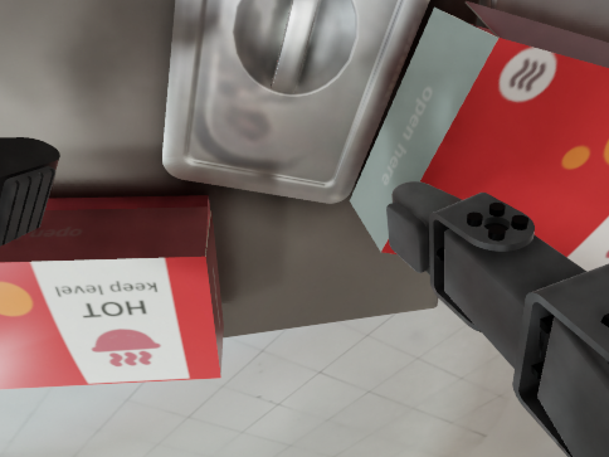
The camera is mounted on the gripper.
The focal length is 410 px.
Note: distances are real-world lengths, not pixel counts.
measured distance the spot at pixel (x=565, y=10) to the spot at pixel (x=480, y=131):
9.2cm
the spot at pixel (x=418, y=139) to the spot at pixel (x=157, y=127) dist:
13.2cm
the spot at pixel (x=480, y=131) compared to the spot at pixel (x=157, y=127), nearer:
the spot at pixel (x=480, y=131)
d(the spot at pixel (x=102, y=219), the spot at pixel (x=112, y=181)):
2.9cm
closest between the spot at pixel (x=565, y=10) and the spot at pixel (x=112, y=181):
the spot at pixel (x=565, y=10)
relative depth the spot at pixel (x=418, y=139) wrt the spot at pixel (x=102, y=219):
-3.3cm
